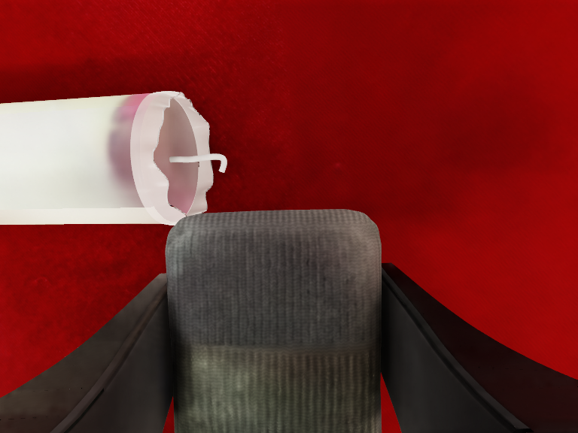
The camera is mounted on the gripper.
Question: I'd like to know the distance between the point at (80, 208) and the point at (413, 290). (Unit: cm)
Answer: 11.4 cm

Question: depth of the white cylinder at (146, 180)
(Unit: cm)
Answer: 13.0 cm

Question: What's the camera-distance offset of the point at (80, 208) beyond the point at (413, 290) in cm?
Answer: 4.4 cm

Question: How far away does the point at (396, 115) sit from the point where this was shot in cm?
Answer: 15.9 cm

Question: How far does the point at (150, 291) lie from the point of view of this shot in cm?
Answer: 10.2 cm

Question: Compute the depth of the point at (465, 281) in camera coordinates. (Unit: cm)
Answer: 16.1 cm

